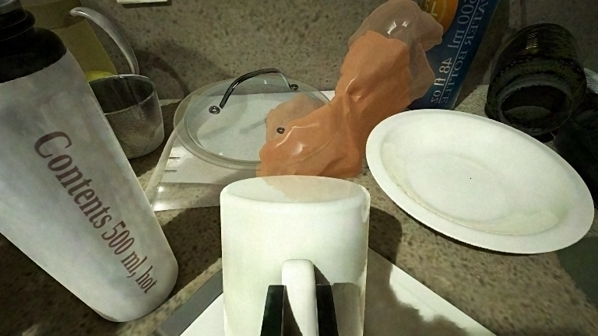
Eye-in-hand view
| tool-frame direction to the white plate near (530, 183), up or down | Down. |
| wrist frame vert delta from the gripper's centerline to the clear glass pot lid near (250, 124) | 0.038 m up. |
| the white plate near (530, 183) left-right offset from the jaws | 0.268 m right. |
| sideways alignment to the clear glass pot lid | 0.060 m left. |
